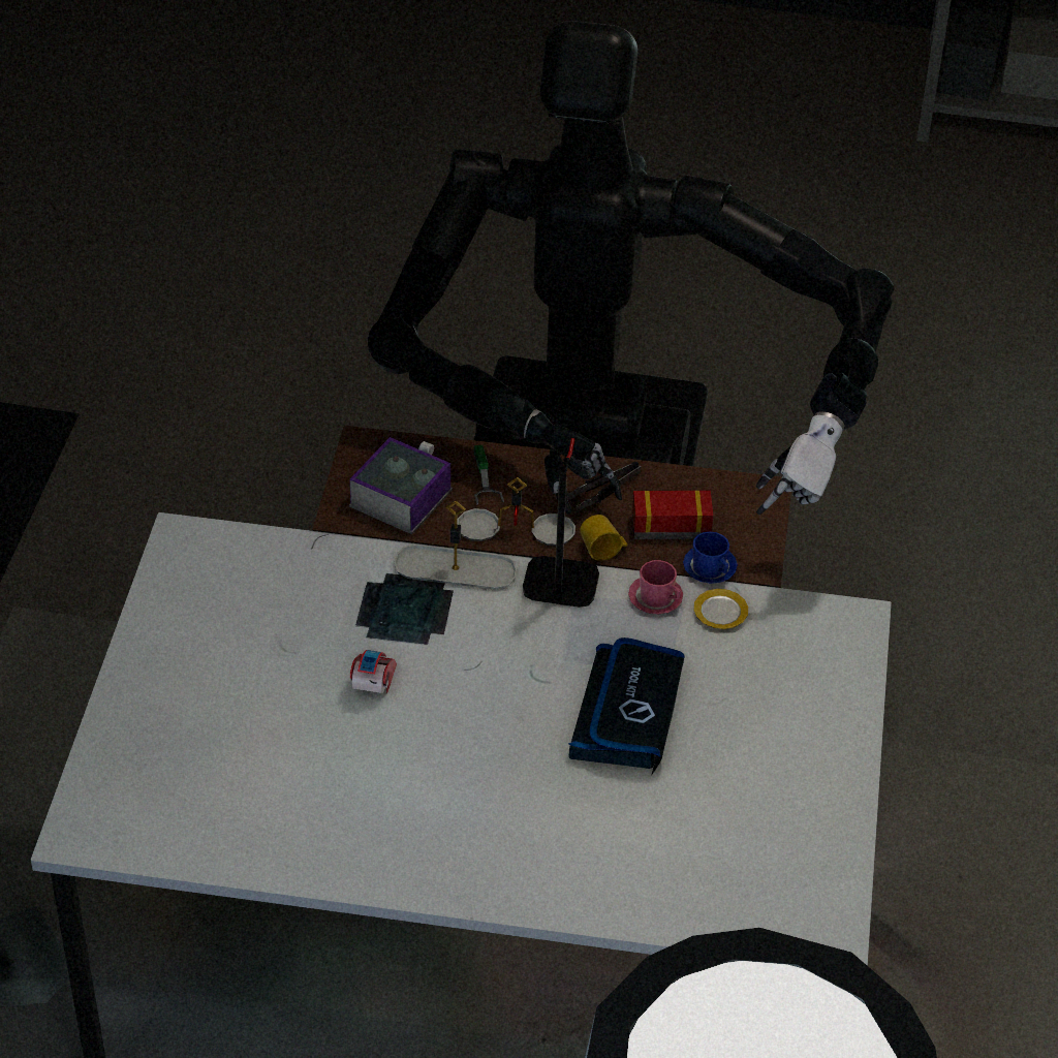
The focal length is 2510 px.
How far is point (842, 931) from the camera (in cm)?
380.3
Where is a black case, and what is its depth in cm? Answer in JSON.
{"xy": [640, 732], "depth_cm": 401.4}
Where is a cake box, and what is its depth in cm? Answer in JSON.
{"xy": [400, 472], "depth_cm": 440.1}
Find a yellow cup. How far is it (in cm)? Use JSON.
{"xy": [593, 529], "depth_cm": 432.9}
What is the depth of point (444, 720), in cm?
408.5
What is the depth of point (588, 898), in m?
3.836
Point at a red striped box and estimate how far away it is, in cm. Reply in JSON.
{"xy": [647, 509], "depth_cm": 436.0}
